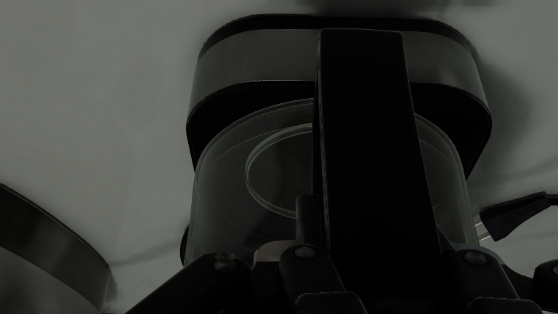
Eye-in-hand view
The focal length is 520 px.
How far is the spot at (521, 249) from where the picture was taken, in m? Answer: Its depth is about 0.436 m.
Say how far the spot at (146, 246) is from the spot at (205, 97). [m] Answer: roughly 0.248 m
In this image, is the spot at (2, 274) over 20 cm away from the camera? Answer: Yep
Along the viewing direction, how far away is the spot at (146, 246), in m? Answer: Maybe 0.439 m.
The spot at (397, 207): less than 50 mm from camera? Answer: Nope
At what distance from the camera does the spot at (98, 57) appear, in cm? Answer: It's 26.8 cm away.
